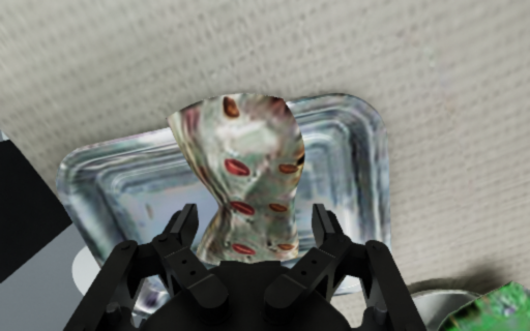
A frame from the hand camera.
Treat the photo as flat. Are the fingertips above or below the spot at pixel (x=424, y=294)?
The fingertips appear above the spot at pixel (x=424, y=294) in the photo.
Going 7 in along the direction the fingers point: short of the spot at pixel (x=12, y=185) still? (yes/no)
No
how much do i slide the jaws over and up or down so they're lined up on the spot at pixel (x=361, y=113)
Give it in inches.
Needs 3.1 in right and 2.8 in up to point at the spot at pixel (x=361, y=113).
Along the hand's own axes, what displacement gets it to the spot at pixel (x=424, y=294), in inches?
Go 6.6 in right, 4.3 in down and 0.7 in forward.
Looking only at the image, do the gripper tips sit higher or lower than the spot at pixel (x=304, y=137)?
The gripper tips are lower in the image.
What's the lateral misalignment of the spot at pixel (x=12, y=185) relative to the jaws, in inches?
12.2 in left, more or less.
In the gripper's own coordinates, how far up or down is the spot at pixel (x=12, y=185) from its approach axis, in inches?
The TCP, moving up or down in the gripper's own frame to center on the spot at pixel (x=12, y=185), needs to go 1.6 in down.
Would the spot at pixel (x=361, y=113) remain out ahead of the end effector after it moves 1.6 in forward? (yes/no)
No
